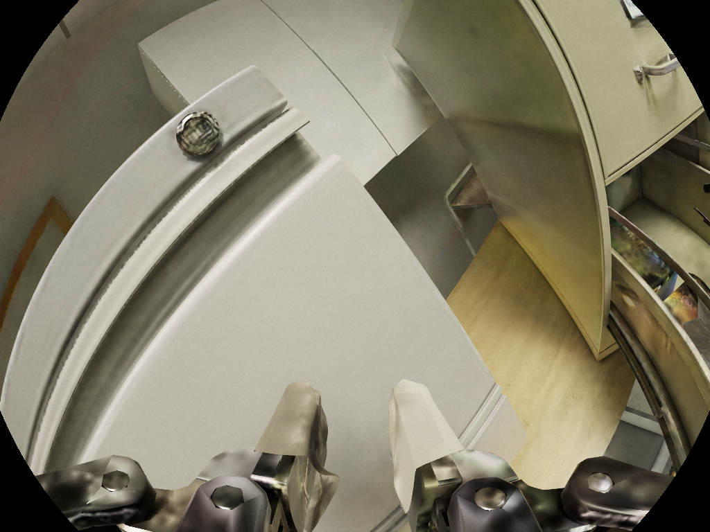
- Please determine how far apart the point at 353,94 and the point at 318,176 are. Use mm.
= 710
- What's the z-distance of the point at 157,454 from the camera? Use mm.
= 87
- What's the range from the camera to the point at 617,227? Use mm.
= 304
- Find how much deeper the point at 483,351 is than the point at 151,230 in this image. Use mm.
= 537
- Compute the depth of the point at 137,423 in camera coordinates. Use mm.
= 83
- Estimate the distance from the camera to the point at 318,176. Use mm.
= 123
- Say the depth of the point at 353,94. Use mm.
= 663
